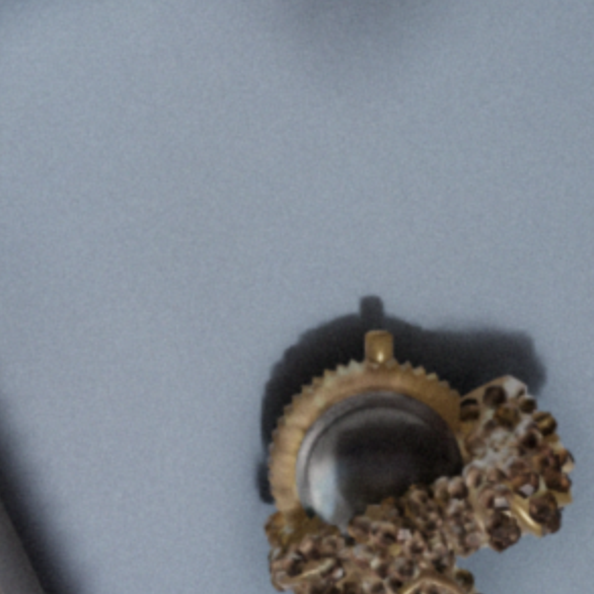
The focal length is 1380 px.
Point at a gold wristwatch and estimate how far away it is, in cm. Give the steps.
Position in the image: (372, 552)
Opposite edges: (271, 432), (500, 552)
Size in the image = √((500 - 271)² + (552 - 432)²) = 259 px
Physical size ≈ 3.1 cm
Distance = focal length × physical size / size in the image = 1380 × 3.1 / 259 = 16.5 cm
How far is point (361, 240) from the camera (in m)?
0.172
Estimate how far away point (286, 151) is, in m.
0.170
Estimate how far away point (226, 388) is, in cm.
17.7
